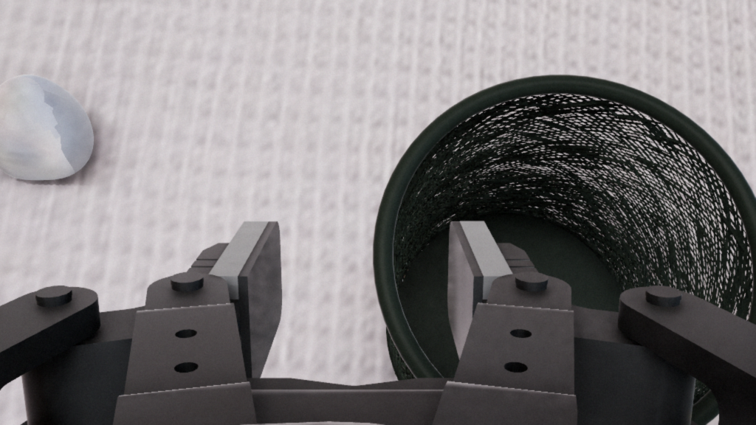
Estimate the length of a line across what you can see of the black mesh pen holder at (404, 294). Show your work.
Actual span ≈ 8.8 cm
Edge pixels: (372, 247), (746, 182)
Span in pixels = √((746 - 372)² + (247 - 182)²) = 380 px
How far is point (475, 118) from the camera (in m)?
0.20
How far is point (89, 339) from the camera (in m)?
0.12
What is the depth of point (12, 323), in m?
0.11
